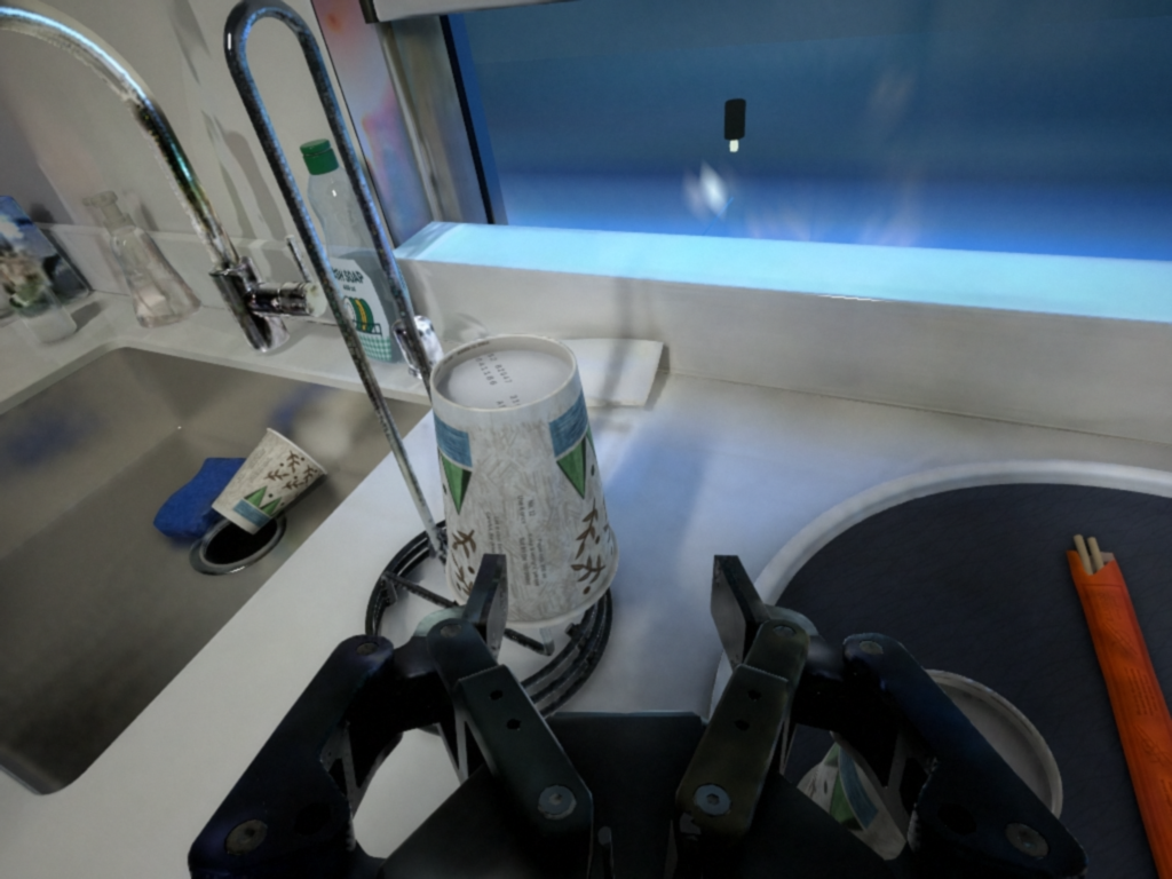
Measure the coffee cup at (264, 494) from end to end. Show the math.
True size ≈ 11.5 cm
Opposite edges: (241, 527), (299, 447)
Size in pixels = sqrt((299 - 241)^2 + (527 - 447)^2) = 99 px
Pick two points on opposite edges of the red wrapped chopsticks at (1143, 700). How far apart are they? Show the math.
True size ≈ 2.7 cm
Opposite edges: (1112, 710), (1162, 695)
Size in pixels = sqrt((1162 - 1112)^2 + (710 - 695)^2) = 52 px
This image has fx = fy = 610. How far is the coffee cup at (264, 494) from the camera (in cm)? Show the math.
Distance from the camera = focal length * true size / size in pixels = 610 * 11.5 / 99 = 70.9 cm
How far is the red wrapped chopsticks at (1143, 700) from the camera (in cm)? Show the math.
Distance from the camera = focal length * true size / size in pixels = 610 * 2.7 / 52 = 31.7 cm
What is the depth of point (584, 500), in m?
0.26
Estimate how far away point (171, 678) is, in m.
0.62
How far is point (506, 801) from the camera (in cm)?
10.3
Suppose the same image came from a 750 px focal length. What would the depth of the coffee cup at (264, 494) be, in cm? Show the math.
Distance from the camera = focal length * true size / size in pixels = 750 * 11.5 / 99 = 87.1 cm
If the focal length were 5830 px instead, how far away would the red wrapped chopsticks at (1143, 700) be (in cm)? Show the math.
Distance from the camera = focal length * true size / size in pixels = 5830 * 2.7 / 52 = 302.7 cm
